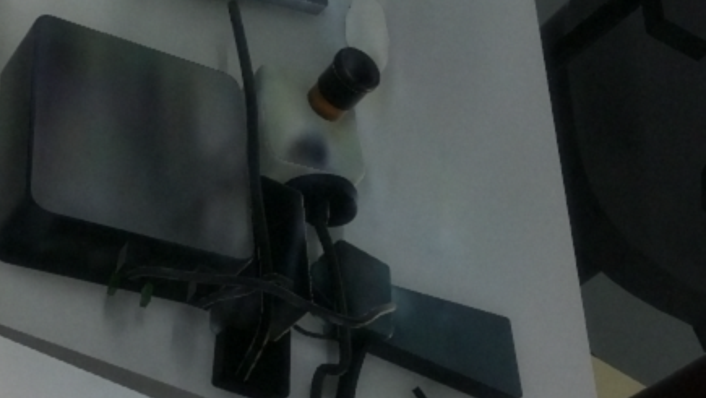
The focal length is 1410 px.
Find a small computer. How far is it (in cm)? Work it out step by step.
Location: (151, 125)
Endpoints: (55, 16), (246, 379)
Apparent span = sqrt((246 - 55)^2 + (379 - 16)^2) = 410 px
Physical span: about 23.8 cm
Distance from the camera = focal length * physical span / apparent span = 1410 * 23.8 / 410 = 81.8 cm
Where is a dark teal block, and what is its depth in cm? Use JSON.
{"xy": [422, 346], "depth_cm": 89.3}
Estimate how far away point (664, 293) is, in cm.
158.9
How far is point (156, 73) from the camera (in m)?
0.845
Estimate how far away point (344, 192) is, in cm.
89.1
